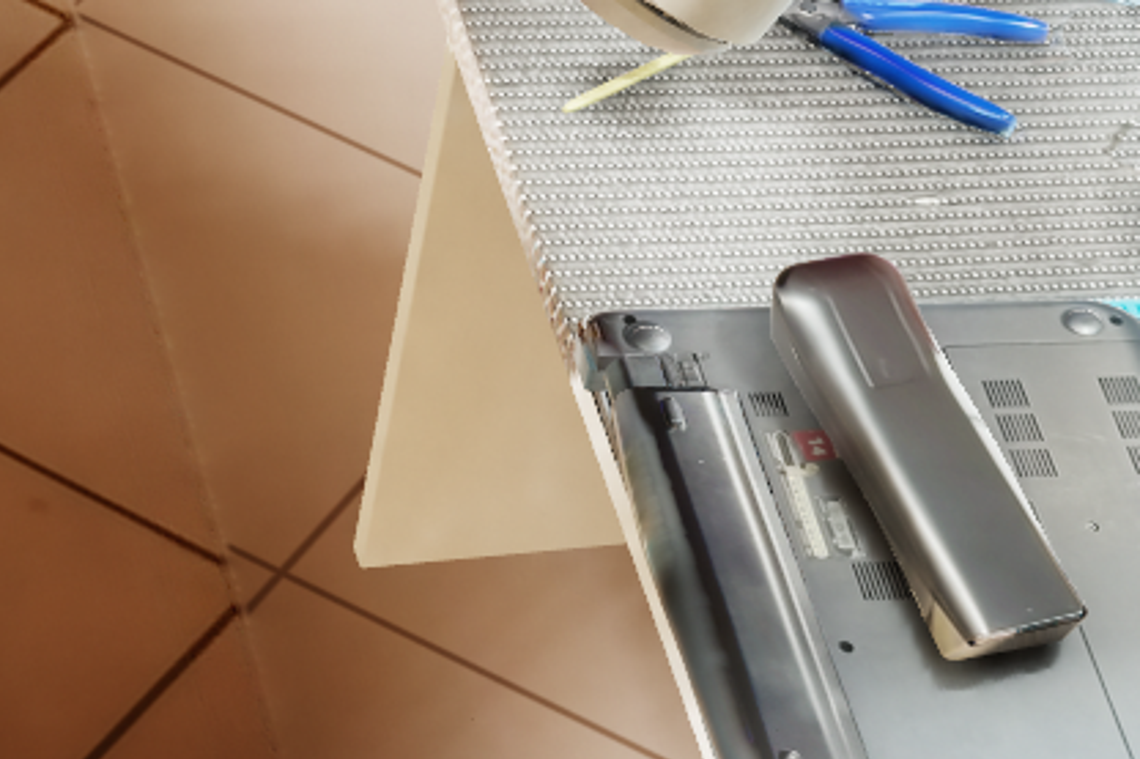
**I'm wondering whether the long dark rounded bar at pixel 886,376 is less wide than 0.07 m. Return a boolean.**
true

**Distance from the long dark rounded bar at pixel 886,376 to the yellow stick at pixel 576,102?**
That's roughly 0.25 m.

